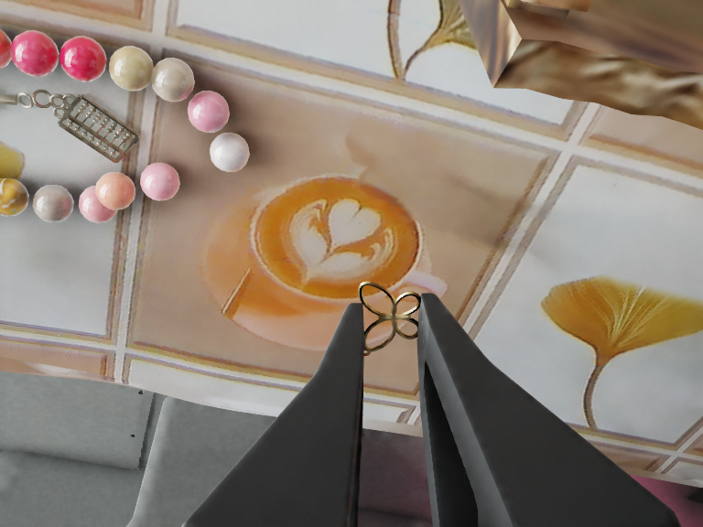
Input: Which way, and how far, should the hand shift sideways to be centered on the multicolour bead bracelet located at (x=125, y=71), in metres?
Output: 0.056m left.
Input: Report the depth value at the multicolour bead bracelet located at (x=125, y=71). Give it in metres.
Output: About 0.143m.
